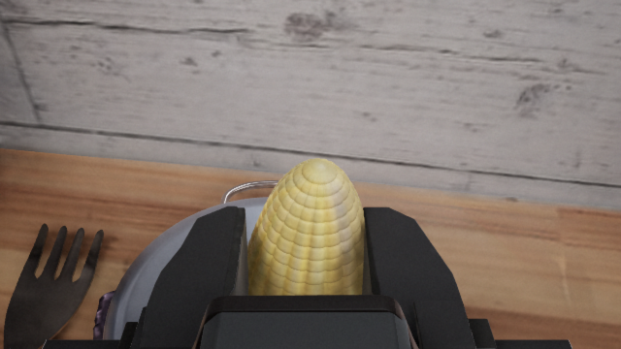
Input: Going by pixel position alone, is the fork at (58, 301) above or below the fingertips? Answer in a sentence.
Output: In the photo, the fork at (58, 301) is below the fingertips.
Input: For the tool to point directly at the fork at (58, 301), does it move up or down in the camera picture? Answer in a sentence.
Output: Go down to aim at the fork at (58, 301).
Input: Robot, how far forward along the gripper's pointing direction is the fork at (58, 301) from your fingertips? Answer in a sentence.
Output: That'd be 4.7 centimetres.
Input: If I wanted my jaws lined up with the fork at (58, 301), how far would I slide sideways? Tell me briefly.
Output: Looks like 8.3 centimetres left.
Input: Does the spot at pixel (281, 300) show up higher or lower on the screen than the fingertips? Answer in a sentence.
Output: The spot at pixel (281, 300) is lower in the picture.
